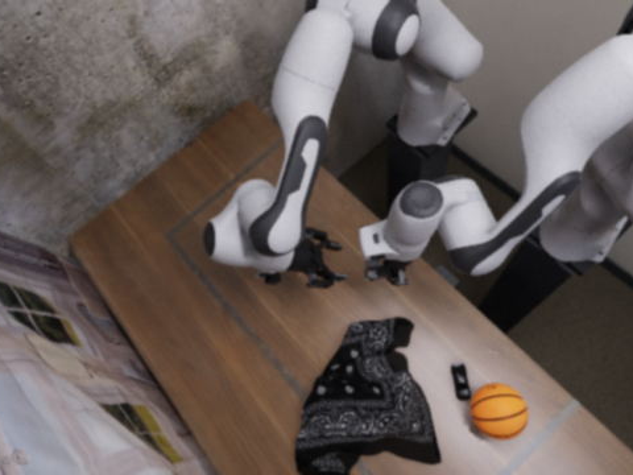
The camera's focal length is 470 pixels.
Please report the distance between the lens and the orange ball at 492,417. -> 1.00 metres
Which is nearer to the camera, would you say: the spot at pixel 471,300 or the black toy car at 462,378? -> The black toy car at 462,378
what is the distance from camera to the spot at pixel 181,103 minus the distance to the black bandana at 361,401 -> 0.29 metres
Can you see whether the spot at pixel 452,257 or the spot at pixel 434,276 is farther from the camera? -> The spot at pixel 434,276
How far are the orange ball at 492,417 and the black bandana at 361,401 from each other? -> 0.28 metres
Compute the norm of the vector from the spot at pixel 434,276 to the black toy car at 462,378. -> 0.26 metres
